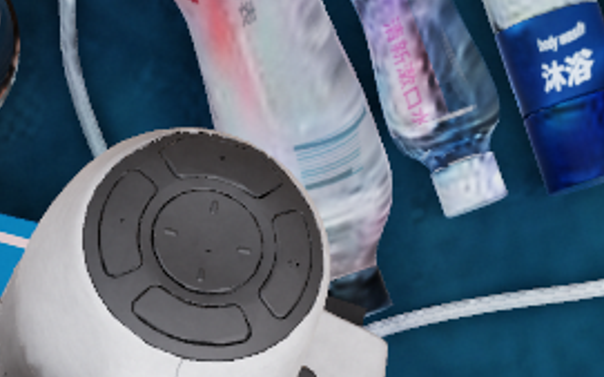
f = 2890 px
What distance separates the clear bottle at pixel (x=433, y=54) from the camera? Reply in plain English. Somewhere near 1.23 metres.
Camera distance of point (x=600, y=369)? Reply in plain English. It's roughly 1.27 metres from the lens.
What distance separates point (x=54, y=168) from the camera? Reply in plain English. It's about 1.27 metres away.
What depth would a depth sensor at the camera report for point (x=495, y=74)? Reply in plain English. The depth is 1.28 metres.
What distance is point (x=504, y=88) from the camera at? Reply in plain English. Estimated at 1.28 metres.
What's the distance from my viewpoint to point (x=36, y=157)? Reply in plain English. The depth is 1.27 metres.
